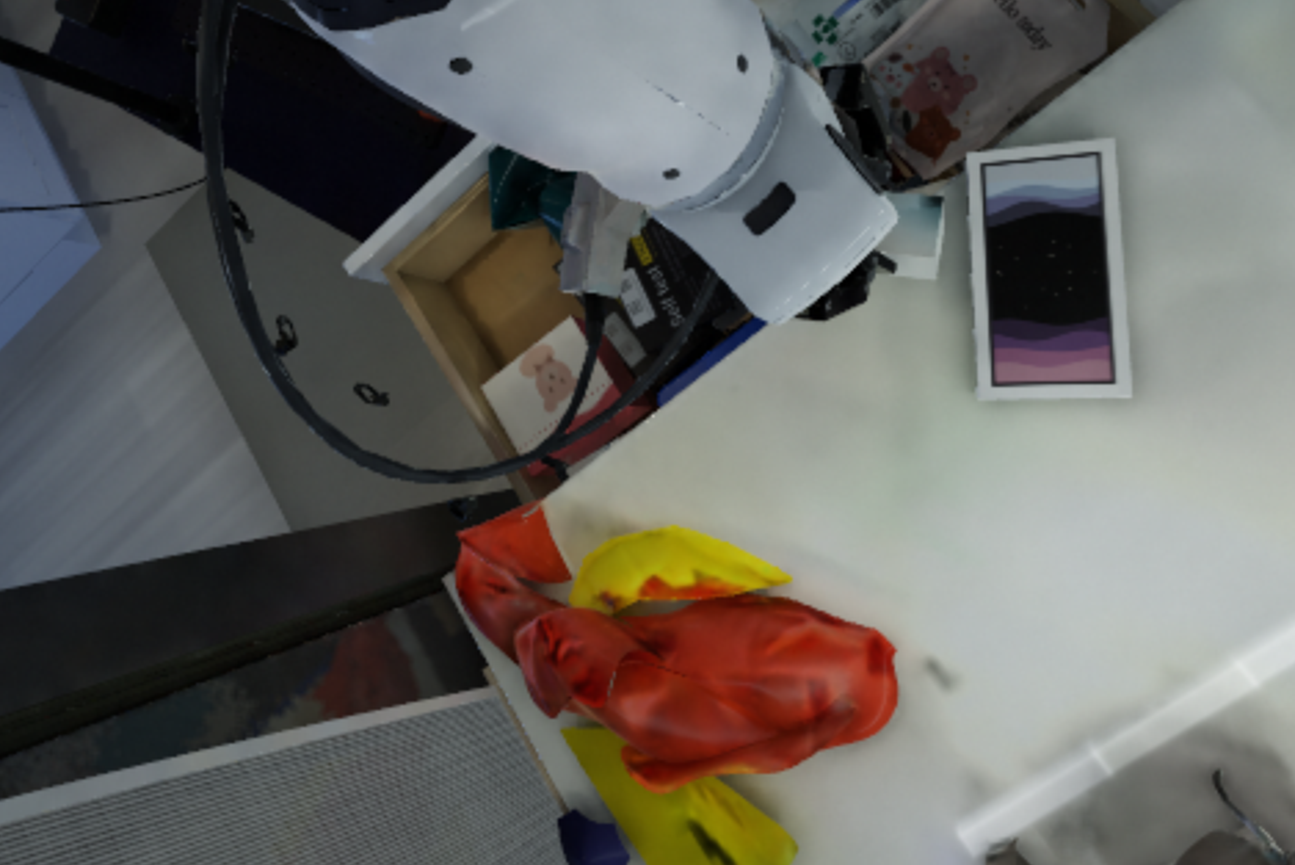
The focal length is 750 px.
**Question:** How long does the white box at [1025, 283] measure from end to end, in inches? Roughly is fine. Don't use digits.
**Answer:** Seven inches.

